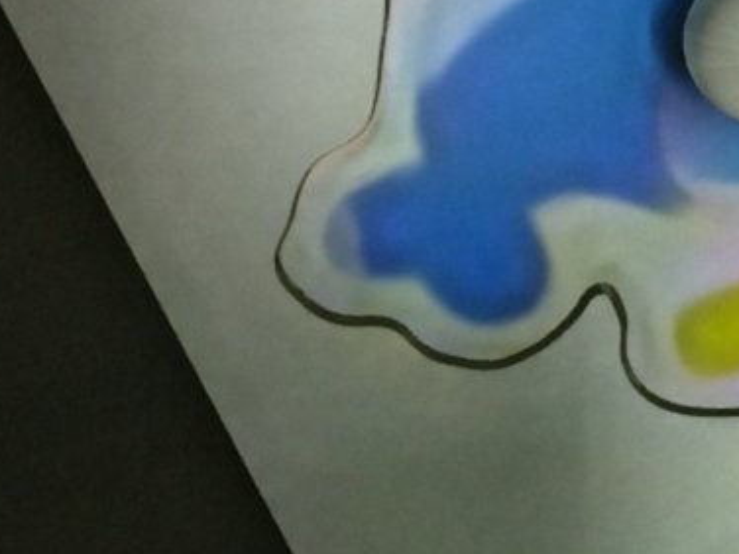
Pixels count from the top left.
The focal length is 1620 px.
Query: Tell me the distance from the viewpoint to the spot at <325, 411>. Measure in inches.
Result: Roughly 5.6 inches
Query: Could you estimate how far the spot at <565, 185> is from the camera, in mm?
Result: Roughly 139 millimeters
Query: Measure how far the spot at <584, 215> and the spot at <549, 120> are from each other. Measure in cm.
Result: Roughly 0.9 centimeters
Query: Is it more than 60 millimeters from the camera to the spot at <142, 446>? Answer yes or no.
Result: Yes
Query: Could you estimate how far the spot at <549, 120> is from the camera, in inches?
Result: Roughly 5.4 inches
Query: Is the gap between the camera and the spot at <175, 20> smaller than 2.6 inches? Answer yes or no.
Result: No
